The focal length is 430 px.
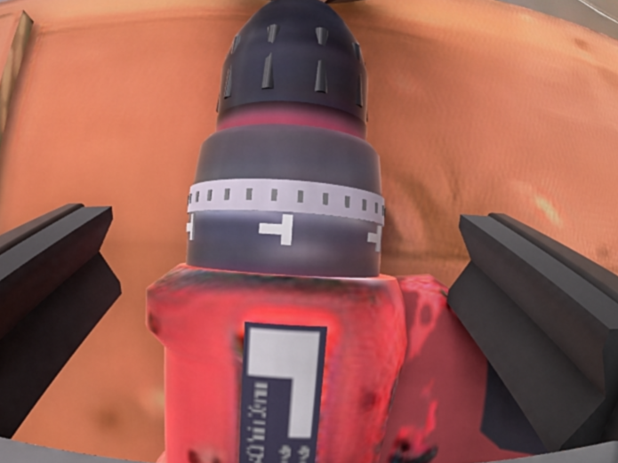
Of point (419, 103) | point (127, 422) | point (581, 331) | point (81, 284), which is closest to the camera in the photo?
point (581, 331)

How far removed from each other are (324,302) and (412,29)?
13.1 centimetres

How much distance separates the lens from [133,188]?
14.4 centimetres

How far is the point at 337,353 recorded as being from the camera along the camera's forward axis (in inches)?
3.26

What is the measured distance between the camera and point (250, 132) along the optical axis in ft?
0.292

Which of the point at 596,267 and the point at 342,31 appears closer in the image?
the point at 596,267

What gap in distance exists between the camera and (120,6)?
0.515 feet

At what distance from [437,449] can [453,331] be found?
30 millimetres

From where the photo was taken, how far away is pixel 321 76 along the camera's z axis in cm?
9.3

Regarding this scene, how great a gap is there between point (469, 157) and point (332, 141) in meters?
0.085

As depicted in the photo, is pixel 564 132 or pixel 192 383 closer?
pixel 192 383

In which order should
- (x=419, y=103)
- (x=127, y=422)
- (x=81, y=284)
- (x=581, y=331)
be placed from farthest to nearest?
(x=419, y=103) → (x=127, y=422) → (x=81, y=284) → (x=581, y=331)

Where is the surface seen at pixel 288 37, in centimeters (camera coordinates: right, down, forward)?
(-0.4, -4.5, 9.3)

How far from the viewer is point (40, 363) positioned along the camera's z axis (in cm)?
5.8

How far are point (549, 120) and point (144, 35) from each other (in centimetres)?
17.0

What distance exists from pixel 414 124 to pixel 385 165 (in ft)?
0.068

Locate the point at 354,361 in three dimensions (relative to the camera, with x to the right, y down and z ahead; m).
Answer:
(0.009, 0.026, 0.084)

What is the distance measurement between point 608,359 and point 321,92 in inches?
3.01

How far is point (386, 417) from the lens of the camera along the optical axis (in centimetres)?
8.9

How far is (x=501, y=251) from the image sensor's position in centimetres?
7.3

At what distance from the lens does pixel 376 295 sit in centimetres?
8.8

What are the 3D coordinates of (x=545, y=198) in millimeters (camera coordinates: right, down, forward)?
(94, -15, 153)
